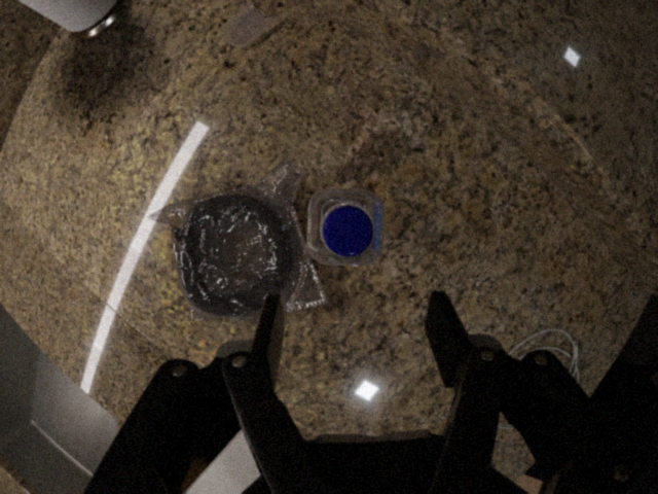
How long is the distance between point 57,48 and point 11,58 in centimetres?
8.4

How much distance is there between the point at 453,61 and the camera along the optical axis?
263 mm

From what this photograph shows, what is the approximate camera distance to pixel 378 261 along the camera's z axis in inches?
14.97

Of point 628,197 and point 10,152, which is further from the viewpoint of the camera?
point 10,152

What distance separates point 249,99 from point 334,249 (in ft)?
0.847

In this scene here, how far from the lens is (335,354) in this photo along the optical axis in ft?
1.294

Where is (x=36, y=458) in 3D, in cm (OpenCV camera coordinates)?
(-92.0, 66.4, 59.5)

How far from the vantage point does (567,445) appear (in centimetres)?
7.5

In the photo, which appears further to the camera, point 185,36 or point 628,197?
point 185,36

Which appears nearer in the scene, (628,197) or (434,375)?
(628,197)

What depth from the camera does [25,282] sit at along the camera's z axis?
1.295ft

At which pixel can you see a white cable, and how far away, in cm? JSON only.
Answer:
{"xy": [575, 358], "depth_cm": 38.7}

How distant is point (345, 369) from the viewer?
0.397 m

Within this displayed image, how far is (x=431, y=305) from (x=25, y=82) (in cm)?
67.2

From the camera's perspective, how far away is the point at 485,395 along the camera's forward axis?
80 mm

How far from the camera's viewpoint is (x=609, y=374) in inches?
49.43

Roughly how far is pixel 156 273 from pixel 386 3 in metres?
0.400

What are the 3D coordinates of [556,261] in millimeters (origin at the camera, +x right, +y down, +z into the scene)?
(309, 20, 377)

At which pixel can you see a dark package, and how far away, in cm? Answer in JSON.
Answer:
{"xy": [260, 224], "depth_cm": 34.6}
